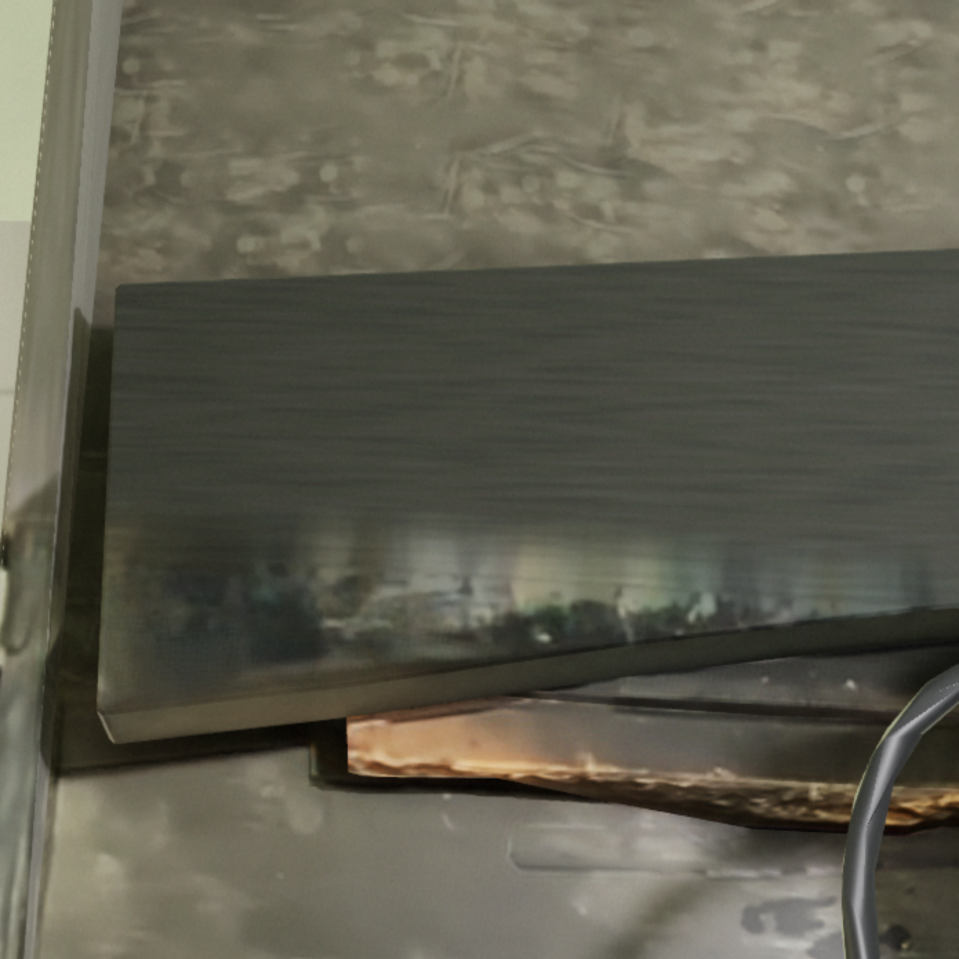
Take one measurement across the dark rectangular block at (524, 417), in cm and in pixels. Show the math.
Physical size ≈ 10.6 cm
Opposite edges: (518, 266), (536, 689)
Size in the image = √((536 − 518)² + (689 − 266)²) = 423 px
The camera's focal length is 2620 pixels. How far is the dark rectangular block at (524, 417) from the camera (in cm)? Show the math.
Depth = focal length × physical size ÷ size in the image = 2620 × 10.6 ÷ 423 = 65.7 cm
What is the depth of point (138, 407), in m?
0.650
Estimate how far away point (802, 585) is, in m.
0.620
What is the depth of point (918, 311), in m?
0.643
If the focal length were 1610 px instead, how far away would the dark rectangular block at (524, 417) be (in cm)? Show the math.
Depth = focal length × physical size ÷ size in the image = 1610 × 10.6 ÷ 423 = 40.3 cm
